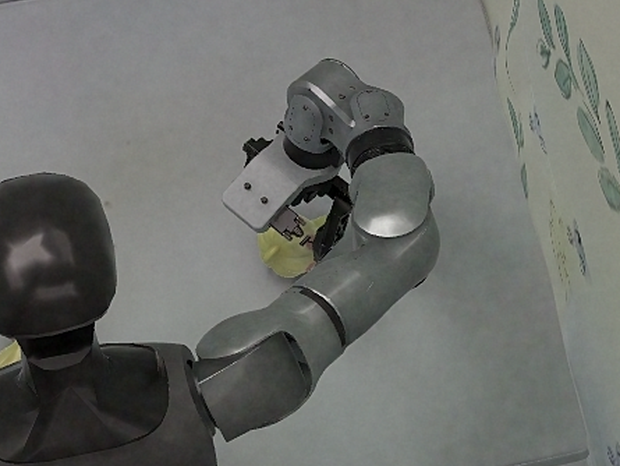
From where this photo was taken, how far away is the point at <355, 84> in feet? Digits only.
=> 9.2
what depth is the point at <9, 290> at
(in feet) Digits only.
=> 7.8
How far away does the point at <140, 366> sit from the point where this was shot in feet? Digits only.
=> 8.4
